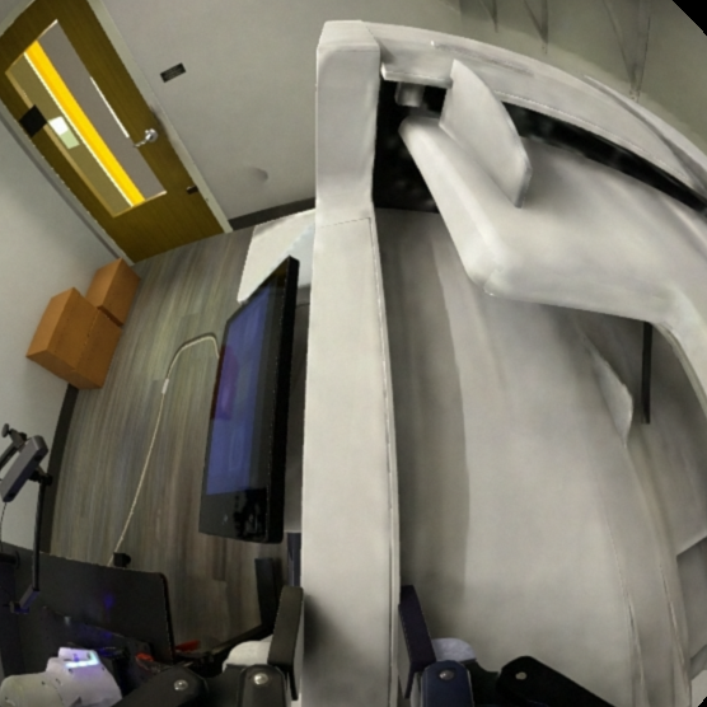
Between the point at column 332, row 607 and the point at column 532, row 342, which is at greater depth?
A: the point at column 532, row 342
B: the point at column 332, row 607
A: the point at column 532, row 342
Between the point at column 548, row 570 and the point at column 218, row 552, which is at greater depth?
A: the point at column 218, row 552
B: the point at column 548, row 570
A: the point at column 218, row 552
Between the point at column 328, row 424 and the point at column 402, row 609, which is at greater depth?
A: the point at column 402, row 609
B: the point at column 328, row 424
B: the point at column 328, row 424
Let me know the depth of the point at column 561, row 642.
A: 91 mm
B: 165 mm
A: 91 mm
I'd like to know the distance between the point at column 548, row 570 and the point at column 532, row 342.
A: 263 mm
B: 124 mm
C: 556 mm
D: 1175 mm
B: 124 mm
